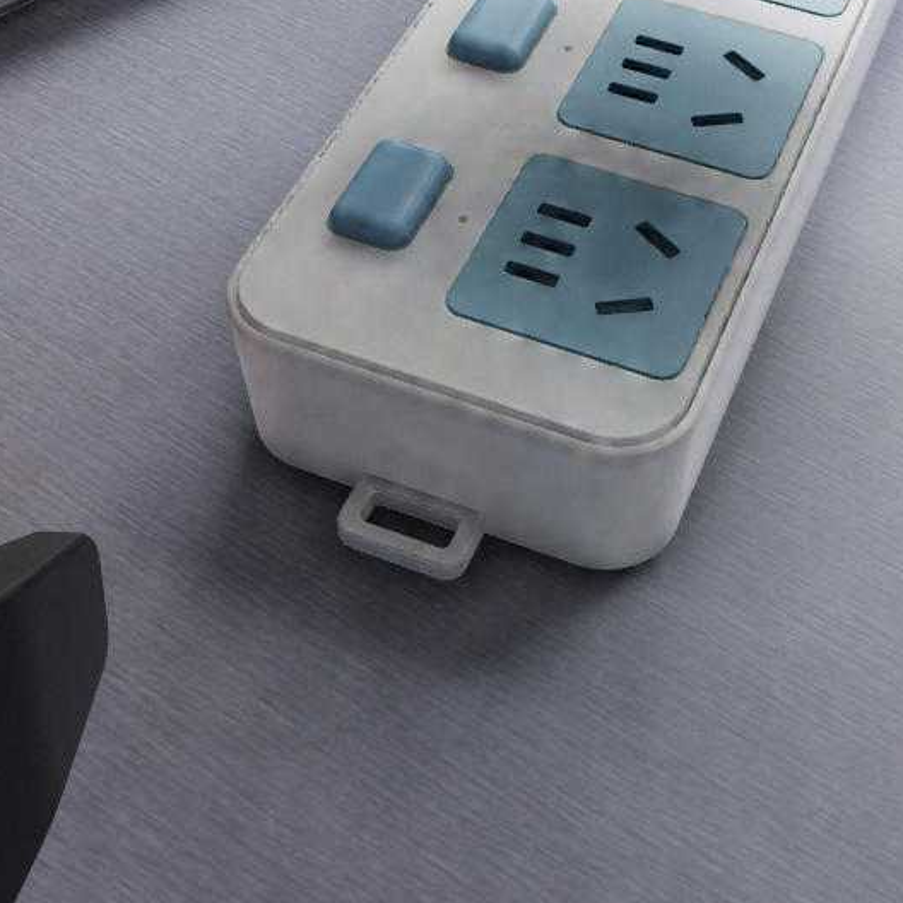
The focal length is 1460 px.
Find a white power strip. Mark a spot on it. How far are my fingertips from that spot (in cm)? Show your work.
Where the fingertips would meet: pixel (679, 615), depth: about 11.0 cm
White power strip: pixel (671, 59), depth: about 23.5 cm
Ahead = object depth - fingertip depth = 23.5 - 11.0 = 12.5 cm
Right of the fingertips: about 0.8 cm
Down from the fingertips: about -7.8 cm
Distance = sqrt(ahead^2 + right^2 + down^2) = sqrt(12.5^2 + 0.8^2 + (-7.8)^2) = 14.8 cm
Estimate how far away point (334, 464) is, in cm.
21.7
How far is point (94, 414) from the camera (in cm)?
22.9
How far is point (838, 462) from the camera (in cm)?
22.8
